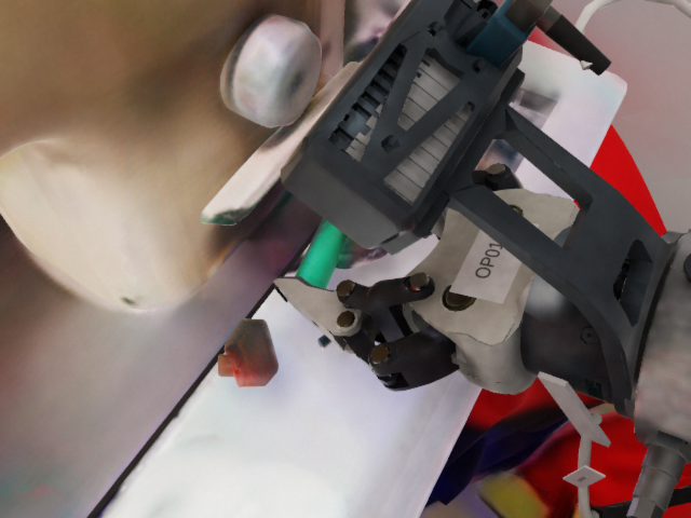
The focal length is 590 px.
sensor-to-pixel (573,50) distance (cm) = 13.8
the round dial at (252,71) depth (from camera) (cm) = 23.1
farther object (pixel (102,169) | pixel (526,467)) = pixel (526,467)
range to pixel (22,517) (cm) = 24.6
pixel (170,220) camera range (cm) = 25.9
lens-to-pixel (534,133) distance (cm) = 15.8
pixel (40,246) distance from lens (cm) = 29.7
